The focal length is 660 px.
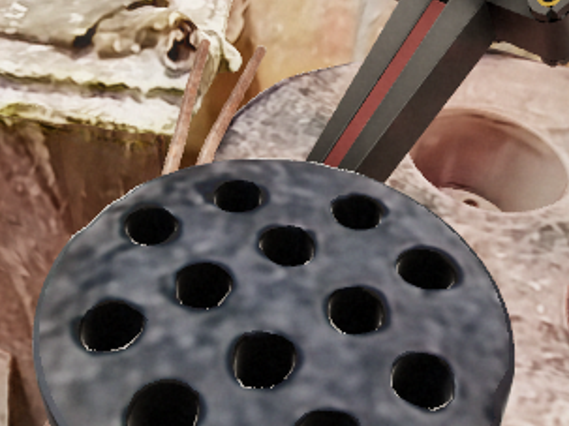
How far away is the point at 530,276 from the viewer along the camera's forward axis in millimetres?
380

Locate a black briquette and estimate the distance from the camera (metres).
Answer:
(308, 410), 0.121 metres

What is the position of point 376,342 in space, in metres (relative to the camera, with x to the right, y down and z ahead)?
(0.018, 0.026, 0.134)

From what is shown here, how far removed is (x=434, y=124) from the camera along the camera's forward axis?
0.501 meters

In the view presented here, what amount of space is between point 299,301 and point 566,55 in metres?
0.113

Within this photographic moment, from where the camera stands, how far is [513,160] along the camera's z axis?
0.515m

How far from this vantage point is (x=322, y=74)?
47.1 centimetres

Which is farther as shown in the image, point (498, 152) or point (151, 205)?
point (498, 152)

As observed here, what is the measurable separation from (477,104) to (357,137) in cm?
33.9

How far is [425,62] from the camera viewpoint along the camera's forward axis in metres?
0.186

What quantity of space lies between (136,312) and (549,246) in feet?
1.051

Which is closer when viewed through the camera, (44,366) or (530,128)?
(44,366)

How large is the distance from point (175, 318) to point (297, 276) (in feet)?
0.094

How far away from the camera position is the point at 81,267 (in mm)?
144

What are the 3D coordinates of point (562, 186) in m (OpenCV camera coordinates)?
(0.192, -0.018, 0.462)

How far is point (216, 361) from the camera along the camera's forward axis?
12.8 centimetres

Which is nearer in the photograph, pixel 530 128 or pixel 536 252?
pixel 536 252

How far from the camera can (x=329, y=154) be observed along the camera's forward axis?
194mm
